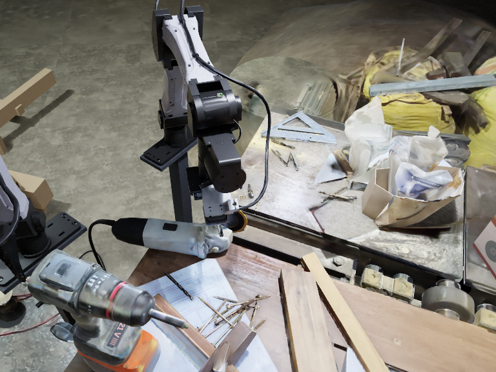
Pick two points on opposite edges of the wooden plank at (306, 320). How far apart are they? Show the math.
True size ≈ 7.3 cm
Endpoints: (287, 324), (324, 317)
Size in the image = √((324 - 287)² + (324 - 317)²) = 38 px
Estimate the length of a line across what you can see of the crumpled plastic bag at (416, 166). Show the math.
True size ≈ 14.8 cm
Endpoints: (411, 136), (423, 200)
Size in the image = √((423 - 411)² + (200 - 136)²) = 65 px
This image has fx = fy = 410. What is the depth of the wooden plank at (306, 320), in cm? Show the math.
Depth = focal length · true size / size in the image = 410 · 7.3 / 38 = 78.8 cm
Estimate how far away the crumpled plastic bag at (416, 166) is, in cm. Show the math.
Depth = focal length · true size / size in the image = 410 · 14.8 / 65 = 93.4 cm
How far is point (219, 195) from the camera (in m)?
0.749
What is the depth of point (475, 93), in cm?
160.3
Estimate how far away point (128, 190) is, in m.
2.198
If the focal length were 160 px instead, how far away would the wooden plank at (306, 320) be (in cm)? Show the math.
Depth = focal length · true size / size in the image = 160 · 7.3 / 38 = 30.7 cm
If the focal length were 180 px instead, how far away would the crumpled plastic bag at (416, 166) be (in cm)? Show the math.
Depth = focal length · true size / size in the image = 180 · 14.8 / 65 = 41.0 cm
